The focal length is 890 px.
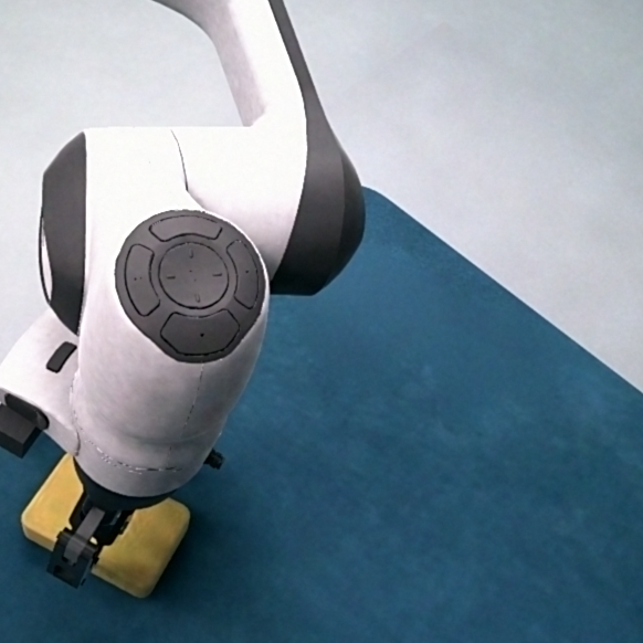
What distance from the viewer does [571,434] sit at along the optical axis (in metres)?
0.846

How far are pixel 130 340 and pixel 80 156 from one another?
0.397 feet

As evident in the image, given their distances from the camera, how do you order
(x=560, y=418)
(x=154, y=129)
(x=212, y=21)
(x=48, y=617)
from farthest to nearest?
(x=560, y=418) > (x=48, y=617) > (x=212, y=21) > (x=154, y=129)

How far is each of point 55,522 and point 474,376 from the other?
1.335 ft

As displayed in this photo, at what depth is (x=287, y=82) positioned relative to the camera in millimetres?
516

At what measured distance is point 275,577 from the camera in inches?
28.30

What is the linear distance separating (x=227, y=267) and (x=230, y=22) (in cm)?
20.3

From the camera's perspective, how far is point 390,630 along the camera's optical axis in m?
0.714

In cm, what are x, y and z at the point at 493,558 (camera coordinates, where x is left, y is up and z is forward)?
(-14.5, -20.0, 76.4)

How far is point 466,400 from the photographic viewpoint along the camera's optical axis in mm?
844

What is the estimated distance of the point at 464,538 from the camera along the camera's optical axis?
76.9cm

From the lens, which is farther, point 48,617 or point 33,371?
point 48,617

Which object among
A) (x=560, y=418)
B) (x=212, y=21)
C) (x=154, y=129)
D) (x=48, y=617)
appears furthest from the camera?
(x=560, y=418)

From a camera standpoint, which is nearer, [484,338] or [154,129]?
[154,129]

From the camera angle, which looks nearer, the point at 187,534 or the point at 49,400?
the point at 49,400

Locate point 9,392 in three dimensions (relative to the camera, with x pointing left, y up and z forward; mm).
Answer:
(177, -40, 498)

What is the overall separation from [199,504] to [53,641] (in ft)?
0.498

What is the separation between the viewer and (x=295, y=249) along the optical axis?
1.588 ft

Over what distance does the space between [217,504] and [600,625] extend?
0.331 meters

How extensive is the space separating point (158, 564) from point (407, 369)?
0.302 meters

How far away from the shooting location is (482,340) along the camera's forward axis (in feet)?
2.902

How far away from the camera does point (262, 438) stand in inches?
30.79

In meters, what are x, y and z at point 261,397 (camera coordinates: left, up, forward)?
(0.054, -0.068, 0.804)
